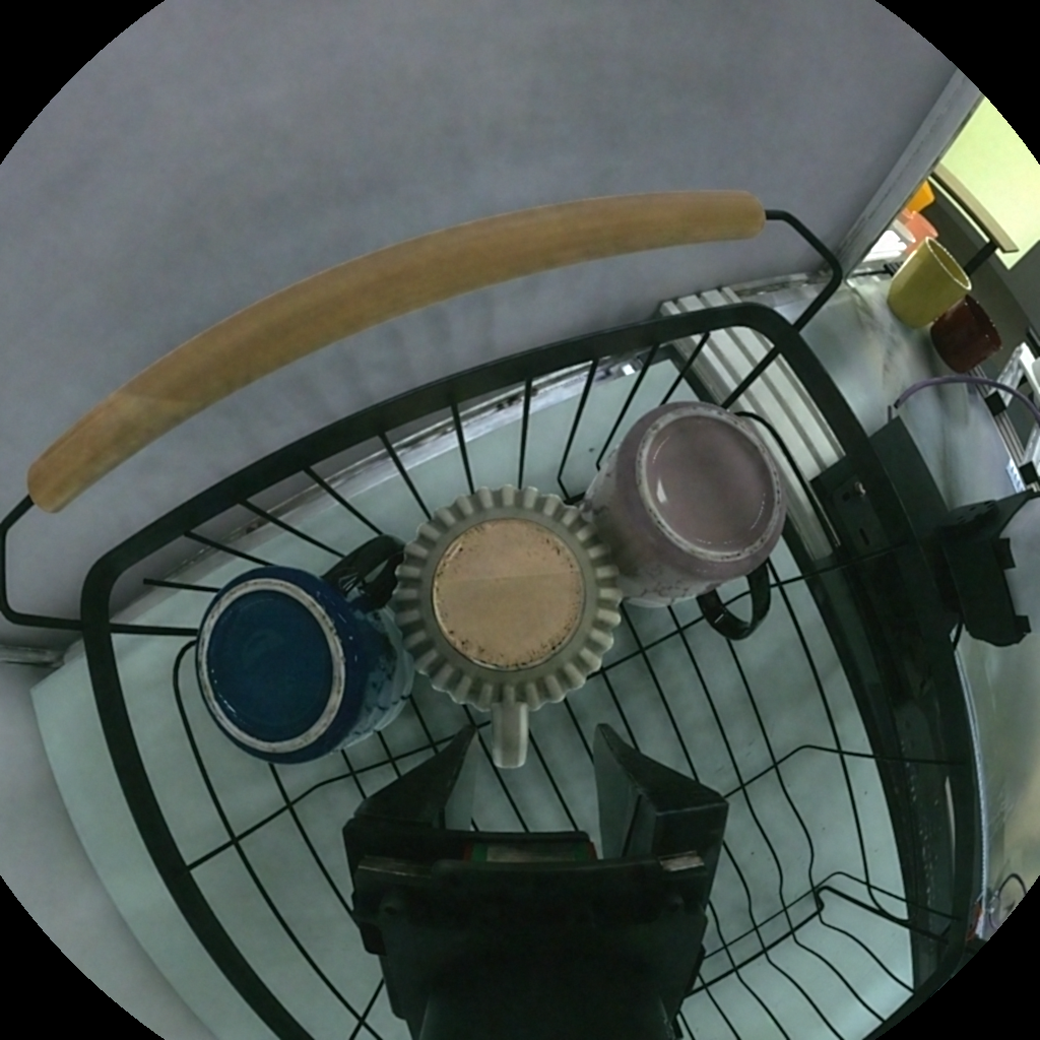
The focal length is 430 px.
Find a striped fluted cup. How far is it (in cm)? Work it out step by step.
Pixel: (528, 579)
Edge pixels: (436, 689), (578, 508)
Size in the image = sqrt((578 - 436)^2 + (689 - 508)^2) = 230 px
Physical size ≈ 9.5 cm
Distance = focal length * physical size / size in the image = 430 * 9.5 / 230 = 17.8 cm
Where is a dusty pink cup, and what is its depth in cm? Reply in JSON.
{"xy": [699, 467], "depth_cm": 17.3}
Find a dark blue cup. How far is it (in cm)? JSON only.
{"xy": [266, 693], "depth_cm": 14.1}
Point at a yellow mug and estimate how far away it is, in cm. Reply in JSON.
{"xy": [922, 297], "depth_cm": 31.0}
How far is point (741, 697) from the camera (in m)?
0.251
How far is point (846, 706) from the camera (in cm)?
24.9
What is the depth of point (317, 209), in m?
0.132
